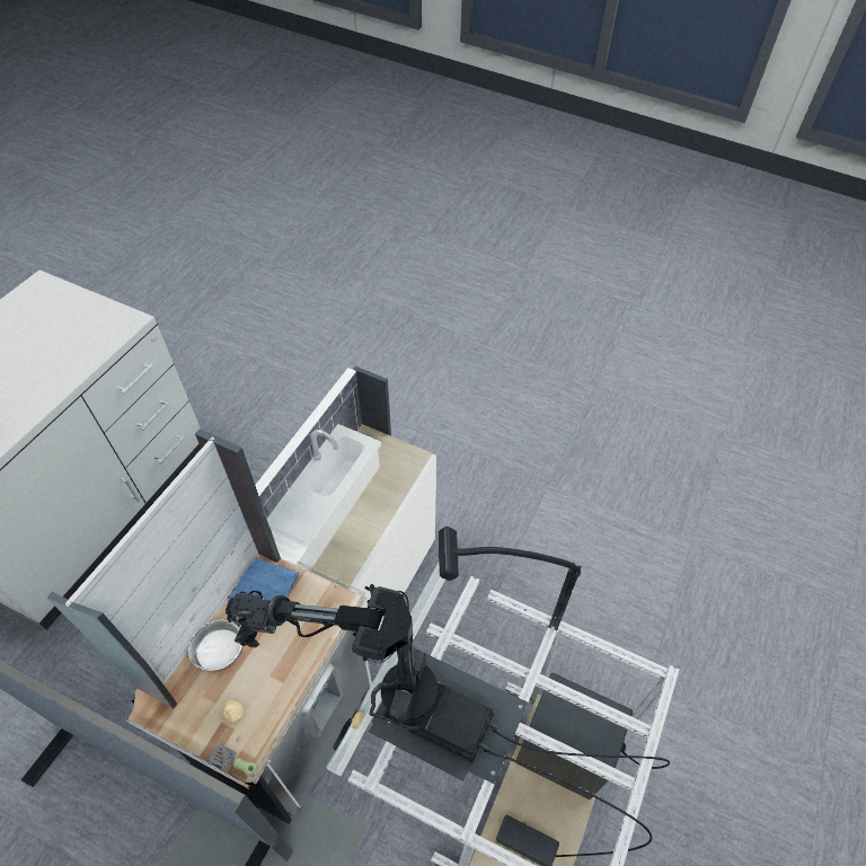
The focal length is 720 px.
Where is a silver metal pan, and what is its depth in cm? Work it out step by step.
Location: (206, 647)
Edge pixels: (215, 620), (215, 673)
Span in pixels = 673 − 620 = 53 px
Real span ≈ 10.6 cm
Distance from the camera = focal length × real span ÷ span in pixels = 720 × 10.6 ÷ 53 = 144.0 cm
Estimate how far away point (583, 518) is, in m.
2.355
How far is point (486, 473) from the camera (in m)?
2.436
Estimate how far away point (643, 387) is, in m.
2.720
